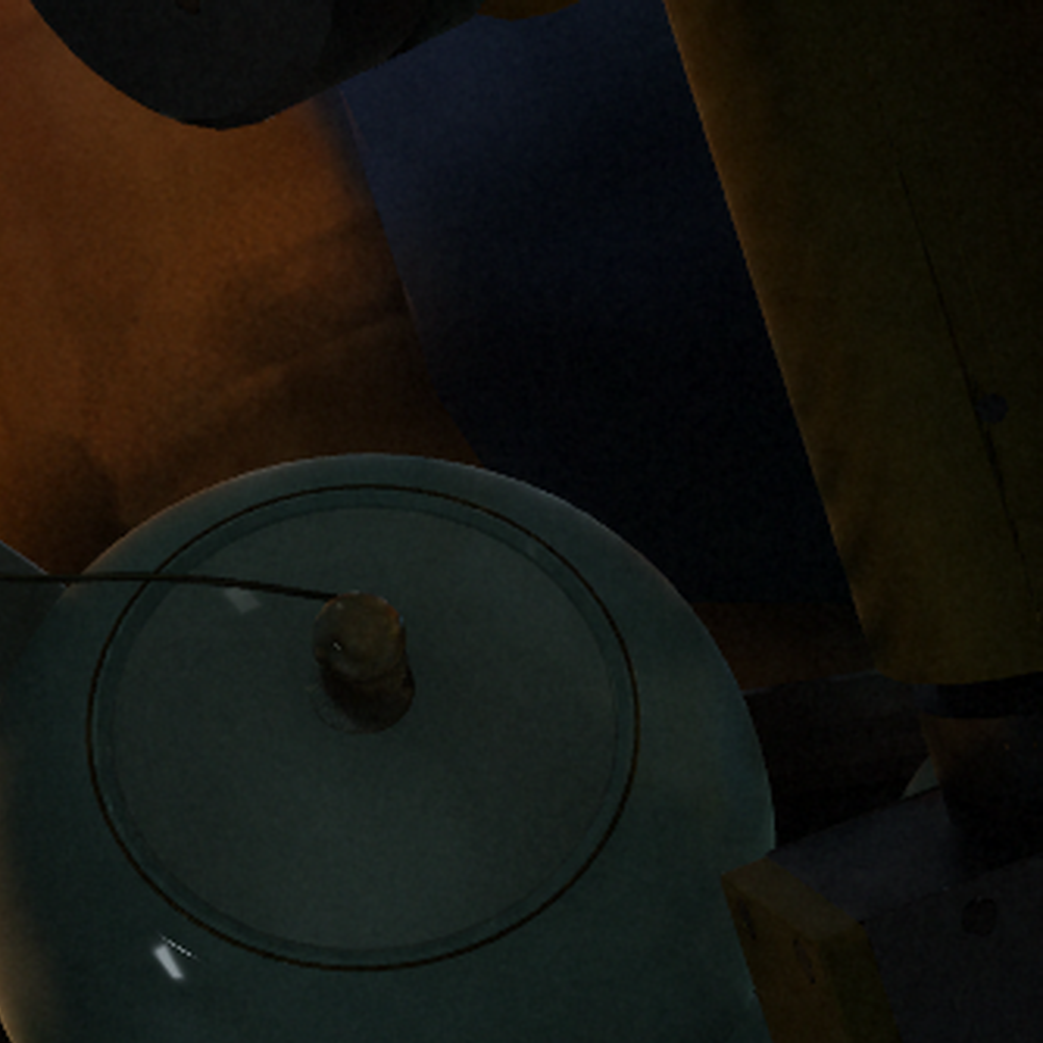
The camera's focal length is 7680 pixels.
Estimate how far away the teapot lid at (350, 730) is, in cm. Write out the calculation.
Actual size ≈ 6.5 cm
Endpoints: (112, 730), (615, 730)
Apparent size = 615 - 112 = 503 px
Depth = focal length · actual size / apparent size = 7680 · 6.5 / 503 = 99.2 cm
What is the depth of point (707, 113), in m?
0.865
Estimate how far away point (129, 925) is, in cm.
99.6
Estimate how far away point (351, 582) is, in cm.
100.4
